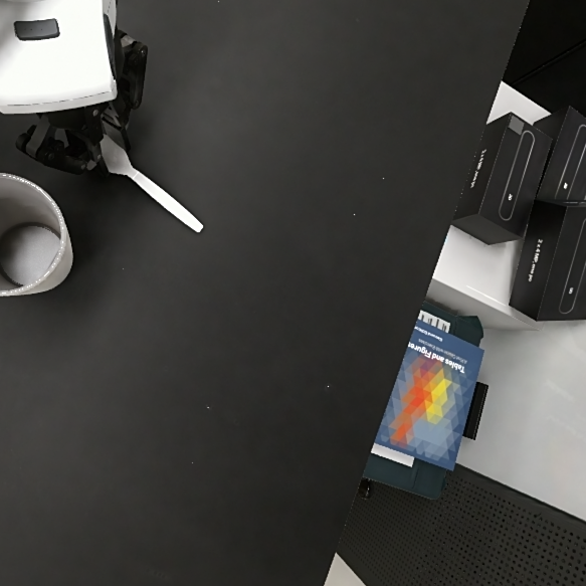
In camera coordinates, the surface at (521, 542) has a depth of 75 centimetres.
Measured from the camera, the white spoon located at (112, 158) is 43 centimetres away.
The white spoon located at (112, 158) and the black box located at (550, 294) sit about 73 centimetres from each other.
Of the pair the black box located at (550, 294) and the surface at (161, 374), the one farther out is the black box located at (550, 294).
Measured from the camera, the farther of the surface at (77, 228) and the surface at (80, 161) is the surface at (77, 228).
